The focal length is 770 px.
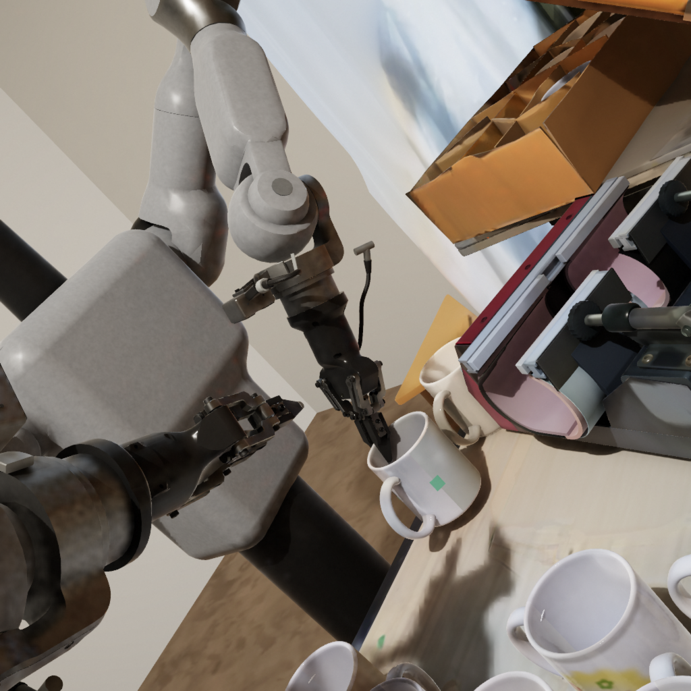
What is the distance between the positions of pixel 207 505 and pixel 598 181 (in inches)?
24.16

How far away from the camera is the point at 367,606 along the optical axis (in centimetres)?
103.7

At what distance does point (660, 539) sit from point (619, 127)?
55.8 cm

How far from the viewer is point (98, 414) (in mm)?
822

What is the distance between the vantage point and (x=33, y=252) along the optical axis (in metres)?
0.891

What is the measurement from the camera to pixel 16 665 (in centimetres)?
31.3

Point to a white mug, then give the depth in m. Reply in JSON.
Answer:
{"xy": [441, 481], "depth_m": 0.798}

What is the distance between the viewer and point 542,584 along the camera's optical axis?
54.3 centimetres

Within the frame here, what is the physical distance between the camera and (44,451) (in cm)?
83.7

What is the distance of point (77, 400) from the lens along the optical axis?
2.666ft

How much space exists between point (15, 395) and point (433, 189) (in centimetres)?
78.7

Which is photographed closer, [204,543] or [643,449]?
[643,449]

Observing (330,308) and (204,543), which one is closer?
(330,308)

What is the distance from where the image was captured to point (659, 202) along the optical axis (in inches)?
28.46

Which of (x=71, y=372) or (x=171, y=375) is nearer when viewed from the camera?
(x=71, y=372)

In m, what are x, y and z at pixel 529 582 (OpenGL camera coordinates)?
(0.167, -0.215, -0.695)

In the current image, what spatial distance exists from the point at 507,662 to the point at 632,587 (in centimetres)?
20.1

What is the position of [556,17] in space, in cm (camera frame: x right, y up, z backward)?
(42.8, 66.4, -155.4)
